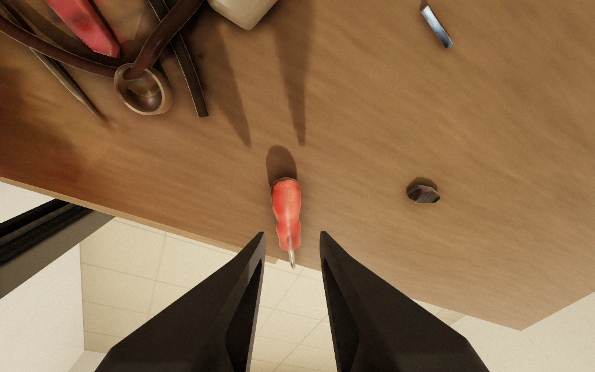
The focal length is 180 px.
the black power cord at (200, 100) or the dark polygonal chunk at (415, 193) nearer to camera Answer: The black power cord
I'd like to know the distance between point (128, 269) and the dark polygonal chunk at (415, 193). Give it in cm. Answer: Around 172.8 centimetres
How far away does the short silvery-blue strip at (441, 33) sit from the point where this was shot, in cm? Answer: Around 10.1 centimetres
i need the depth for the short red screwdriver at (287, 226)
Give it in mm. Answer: Around 138 millimetres
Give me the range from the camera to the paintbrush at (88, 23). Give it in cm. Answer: Around 9.1 centimetres
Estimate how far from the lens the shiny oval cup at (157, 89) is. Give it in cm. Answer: Around 10.9 centimetres
